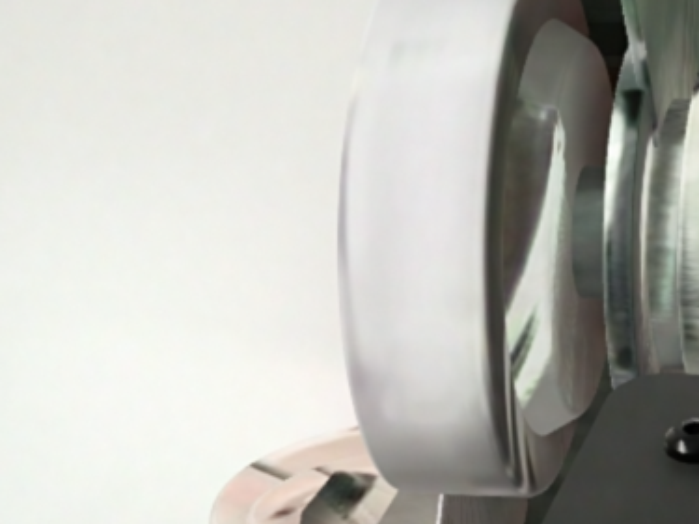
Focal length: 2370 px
sensor-to-white wheel at (457, 248) distance: 15.2 inches
measured depth of the surface at (610, 178): 15.4 inches
the surface at (565, 217) distance from viewpoint: 16.3 inches
the surface at (608, 461) compared to the surface at (433, 304), nearer: the surface at (608, 461)
camera depth of the surface at (470, 299): 15.2 inches
estimated depth of the surface at (472, 191): 15.1 inches
the surface at (433, 304) ↔ the white wheel at (457, 248) distance: 0.4 inches
